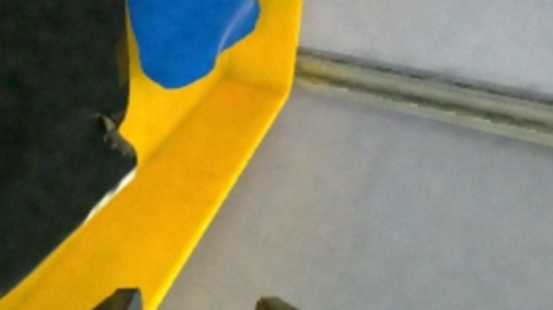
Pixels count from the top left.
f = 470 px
measured depth of the blue cloth at column 179, row 26 (centimetres): 24.6
depth at the point at column 302, row 193 (centimetres): 36.5
the point at column 250, row 85 to the point at column 469, row 226 depth separation (centimetres): 5.7
